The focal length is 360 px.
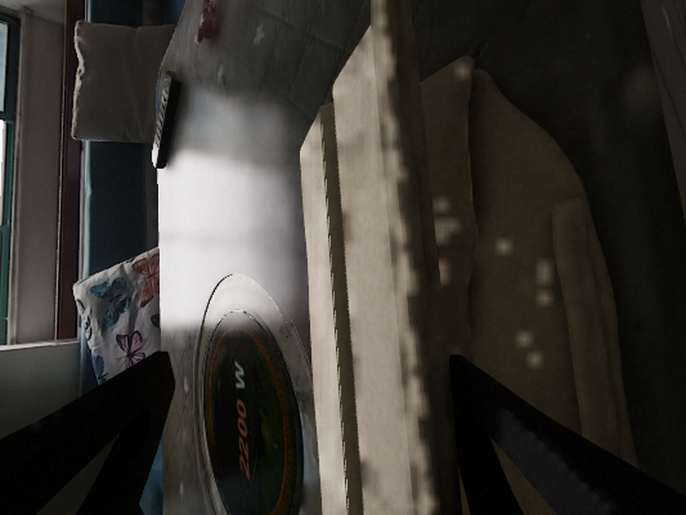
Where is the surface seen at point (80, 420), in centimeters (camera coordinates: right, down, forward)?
(-4.7, 2.9, 6.4)

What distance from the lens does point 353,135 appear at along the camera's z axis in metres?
0.156

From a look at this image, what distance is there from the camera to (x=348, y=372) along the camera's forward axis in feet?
0.564

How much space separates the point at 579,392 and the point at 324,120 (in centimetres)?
16.2

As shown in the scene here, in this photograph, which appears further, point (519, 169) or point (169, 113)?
point (169, 113)

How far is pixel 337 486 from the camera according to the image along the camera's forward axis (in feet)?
0.579

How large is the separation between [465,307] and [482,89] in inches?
3.68

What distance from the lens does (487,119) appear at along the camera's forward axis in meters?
0.150

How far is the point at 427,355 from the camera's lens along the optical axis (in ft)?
0.295

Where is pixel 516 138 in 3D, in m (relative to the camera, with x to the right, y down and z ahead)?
(0.069, -0.047, 0.141)

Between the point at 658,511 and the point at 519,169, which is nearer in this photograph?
the point at 658,511

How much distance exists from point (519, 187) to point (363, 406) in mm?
110

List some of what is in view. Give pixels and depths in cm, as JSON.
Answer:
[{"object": "pink looped band", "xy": [202, 32], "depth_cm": 43.7}, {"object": "black remote control", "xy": [171, 80], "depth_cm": 53.0}]

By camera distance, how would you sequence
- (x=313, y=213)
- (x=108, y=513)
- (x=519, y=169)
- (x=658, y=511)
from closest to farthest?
(x=658, y=511), (x=108, y=513), (x=519, y=169), (x=313, y=213)

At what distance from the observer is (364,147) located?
147 mm

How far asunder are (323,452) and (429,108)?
18.3cm

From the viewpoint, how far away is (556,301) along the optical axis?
12.8 centimetres

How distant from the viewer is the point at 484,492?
84mm
